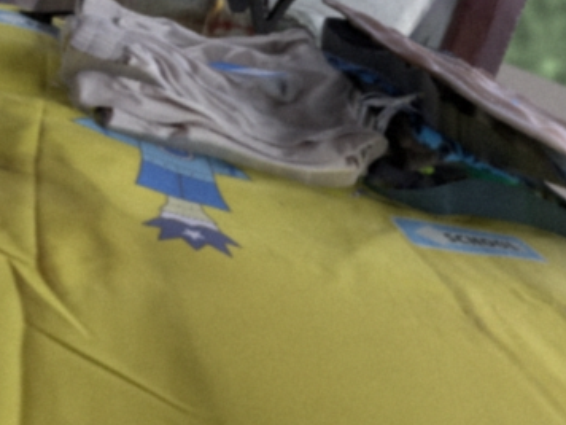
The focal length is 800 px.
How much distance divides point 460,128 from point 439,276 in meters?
0.17

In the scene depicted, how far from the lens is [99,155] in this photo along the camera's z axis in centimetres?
55.3

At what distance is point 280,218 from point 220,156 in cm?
9.2

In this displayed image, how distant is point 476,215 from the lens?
0.72 meters

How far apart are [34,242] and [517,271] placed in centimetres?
37.0

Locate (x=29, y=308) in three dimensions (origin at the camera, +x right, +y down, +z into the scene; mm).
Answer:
(-105, 39, 356)

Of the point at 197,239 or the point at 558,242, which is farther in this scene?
the point at 558,242

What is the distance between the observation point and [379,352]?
1.406 ft

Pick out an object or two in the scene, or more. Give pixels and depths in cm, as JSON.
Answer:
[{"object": "crumpled beige garment", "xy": [247, 70], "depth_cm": 78.8}]

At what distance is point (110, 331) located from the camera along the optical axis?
358 millimetres

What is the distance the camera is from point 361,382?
39.3cm

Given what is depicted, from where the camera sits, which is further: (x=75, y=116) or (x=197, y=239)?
(x=75, y=116)

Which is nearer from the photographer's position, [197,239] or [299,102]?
[197,239]

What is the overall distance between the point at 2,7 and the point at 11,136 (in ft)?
1.26

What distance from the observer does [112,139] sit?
593mm

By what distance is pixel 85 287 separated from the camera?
38.8 cm

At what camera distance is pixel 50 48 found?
744 mm

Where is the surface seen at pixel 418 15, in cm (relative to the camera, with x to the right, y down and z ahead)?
(21.4, -31.2, 122.5)
